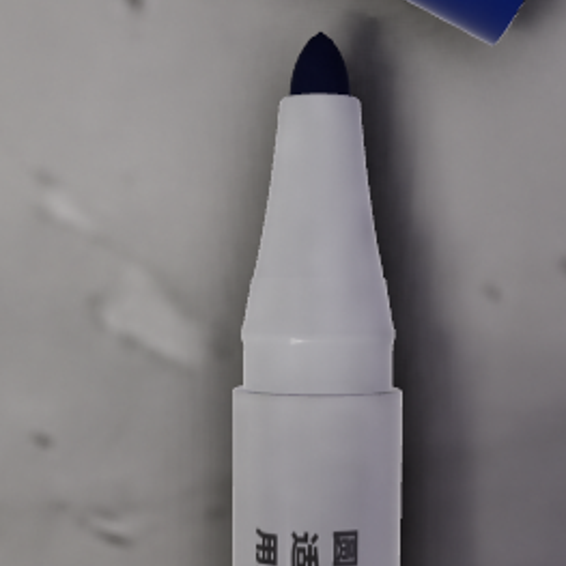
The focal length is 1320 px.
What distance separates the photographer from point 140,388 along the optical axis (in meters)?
0.109

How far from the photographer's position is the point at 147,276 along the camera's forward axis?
0.109 m

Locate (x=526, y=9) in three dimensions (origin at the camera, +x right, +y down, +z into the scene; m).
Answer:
(0.020, -0.022, 0.109)

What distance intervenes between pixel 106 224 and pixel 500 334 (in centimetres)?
3.3

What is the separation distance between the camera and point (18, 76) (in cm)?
10.8

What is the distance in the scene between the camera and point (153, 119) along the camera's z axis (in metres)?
0.109

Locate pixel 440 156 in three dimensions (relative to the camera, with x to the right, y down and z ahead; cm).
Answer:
(1.3, -1.0, 10.9)

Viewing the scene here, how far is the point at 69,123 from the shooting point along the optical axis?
0.108 m

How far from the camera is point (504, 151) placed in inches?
4.30

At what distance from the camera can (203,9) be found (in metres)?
0.109

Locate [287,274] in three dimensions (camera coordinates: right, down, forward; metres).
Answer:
(0.000, -0.001, 0.098)

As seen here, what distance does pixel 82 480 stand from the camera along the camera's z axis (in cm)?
10.8

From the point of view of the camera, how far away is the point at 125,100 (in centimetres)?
10.9
